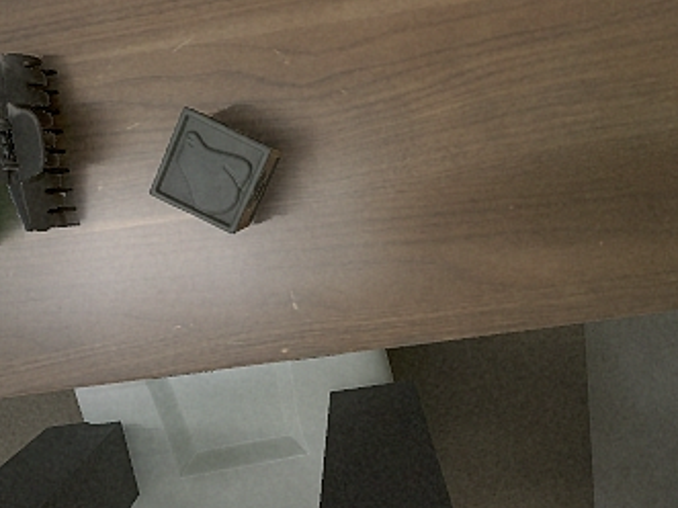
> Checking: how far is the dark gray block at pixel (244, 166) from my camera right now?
I'd say 0.318 meters.
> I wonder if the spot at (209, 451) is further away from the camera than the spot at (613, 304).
yes
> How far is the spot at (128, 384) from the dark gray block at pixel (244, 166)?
About 0.724 meters apart.
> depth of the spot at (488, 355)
Around 1.268 meters.
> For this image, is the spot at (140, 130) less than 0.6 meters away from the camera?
yes
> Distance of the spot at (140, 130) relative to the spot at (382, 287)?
Close to 0.189 meters.
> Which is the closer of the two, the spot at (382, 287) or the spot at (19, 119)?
That's the spot at (19, 119).
